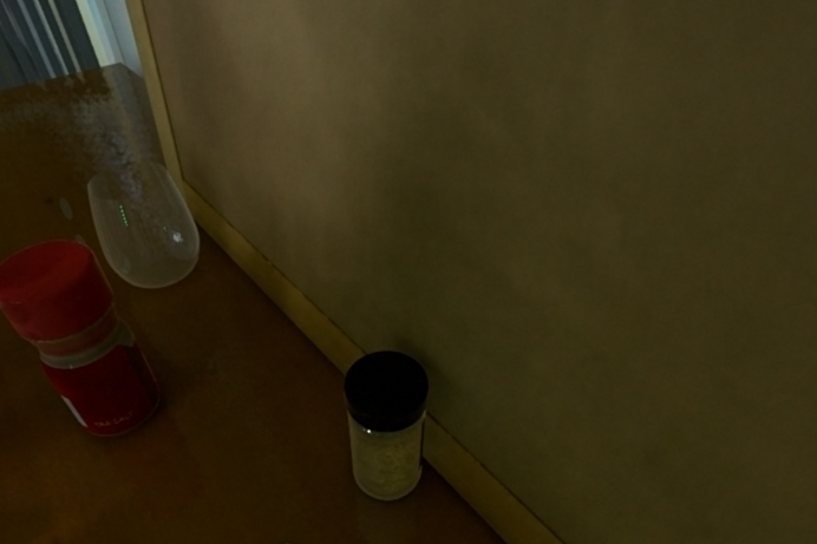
Check whether the width of the clear glass @ <135, 215> is under 10cm.
1) No 2) Yes
2) Yes
How long is the clear glass @ <135, 215> physically?
1) 20.8cm 2) 39.4cm 3) 11.0cm
3) 11.0cm
In terms of distance to the camera, which is greater: the red lidded spice container @ <85, 379> or the clear glass @ <135, 215>?
1) the red lidded spice container 2) the clear glass
2) the clear glass
